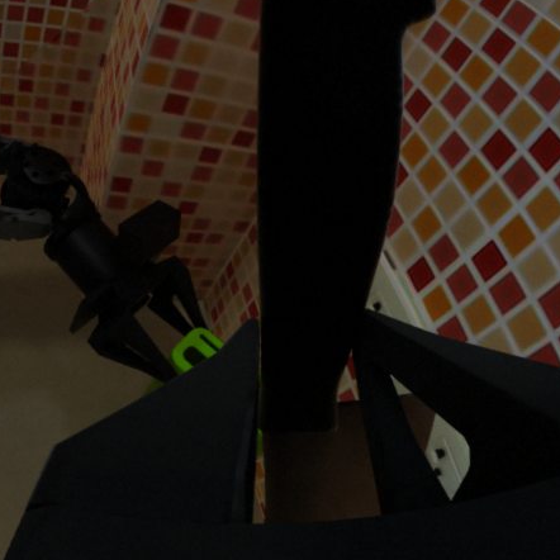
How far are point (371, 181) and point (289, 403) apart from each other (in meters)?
0.062

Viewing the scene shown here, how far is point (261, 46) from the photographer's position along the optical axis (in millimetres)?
67

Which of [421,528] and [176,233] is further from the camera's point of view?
[176,233]

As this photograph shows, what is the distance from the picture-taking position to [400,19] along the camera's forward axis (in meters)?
0.061

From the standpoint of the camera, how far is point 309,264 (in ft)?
0.282

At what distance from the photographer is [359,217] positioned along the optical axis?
81mm

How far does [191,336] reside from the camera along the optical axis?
0.344m

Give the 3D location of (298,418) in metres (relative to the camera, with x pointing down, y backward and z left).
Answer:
(0.039, -0.112, -0.005)

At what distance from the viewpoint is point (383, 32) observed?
0.204 ft

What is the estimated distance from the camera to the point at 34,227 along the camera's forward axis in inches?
12.32

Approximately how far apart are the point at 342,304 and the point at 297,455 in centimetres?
6.9

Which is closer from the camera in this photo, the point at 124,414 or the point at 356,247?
the point at 124,414

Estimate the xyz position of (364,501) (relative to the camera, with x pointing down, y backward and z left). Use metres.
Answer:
(0.094, -0.158, -0.036)

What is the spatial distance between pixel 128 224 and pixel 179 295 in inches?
4.08

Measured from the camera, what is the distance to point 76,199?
0.314 m

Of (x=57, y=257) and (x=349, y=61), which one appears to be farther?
(x=57, y=257)

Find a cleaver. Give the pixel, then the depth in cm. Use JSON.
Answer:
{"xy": [322, 62], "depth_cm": 6.5}

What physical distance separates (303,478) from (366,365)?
0.230 feet
